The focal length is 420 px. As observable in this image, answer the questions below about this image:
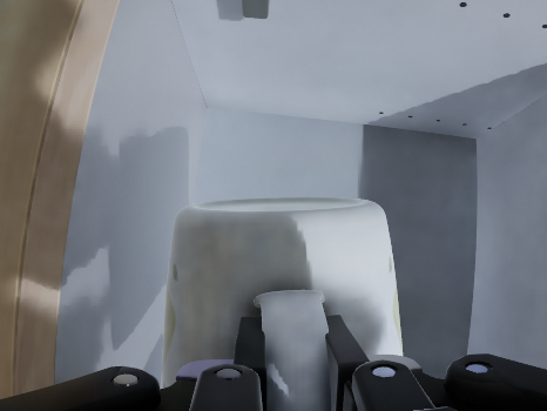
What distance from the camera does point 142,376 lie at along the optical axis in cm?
7.2

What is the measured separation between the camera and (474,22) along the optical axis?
0.230m

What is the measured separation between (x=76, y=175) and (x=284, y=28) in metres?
0.183

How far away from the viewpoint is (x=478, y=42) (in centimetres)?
25.2

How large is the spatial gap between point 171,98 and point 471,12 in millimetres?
214

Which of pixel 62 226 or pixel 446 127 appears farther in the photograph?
pixel 446 127

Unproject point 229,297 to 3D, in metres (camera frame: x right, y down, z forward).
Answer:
(-0.013, 0.029, 0.127)

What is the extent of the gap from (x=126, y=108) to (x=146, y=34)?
0.153ft

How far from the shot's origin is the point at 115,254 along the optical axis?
210 mm

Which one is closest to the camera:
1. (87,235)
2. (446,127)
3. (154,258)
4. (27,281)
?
(27,281)

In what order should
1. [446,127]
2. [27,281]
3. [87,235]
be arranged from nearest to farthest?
[27,281]
[87,235]
[446,127]

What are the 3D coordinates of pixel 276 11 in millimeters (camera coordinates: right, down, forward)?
(2, -125, 250)

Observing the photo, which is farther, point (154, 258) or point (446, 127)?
point (446, 127)

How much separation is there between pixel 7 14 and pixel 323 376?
205mm

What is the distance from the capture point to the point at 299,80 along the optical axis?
0.354 meters

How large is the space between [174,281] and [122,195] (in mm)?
87

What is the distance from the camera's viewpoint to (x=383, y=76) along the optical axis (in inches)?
12.90

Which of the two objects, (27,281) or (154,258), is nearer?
(27,281)

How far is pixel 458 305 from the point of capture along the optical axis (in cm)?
42.4

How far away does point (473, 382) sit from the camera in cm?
6.6

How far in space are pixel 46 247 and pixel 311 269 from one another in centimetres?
10.4

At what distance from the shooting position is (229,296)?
0.127 metres

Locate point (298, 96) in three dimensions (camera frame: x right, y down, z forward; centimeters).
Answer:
(2.5, -10.4, 39.1)
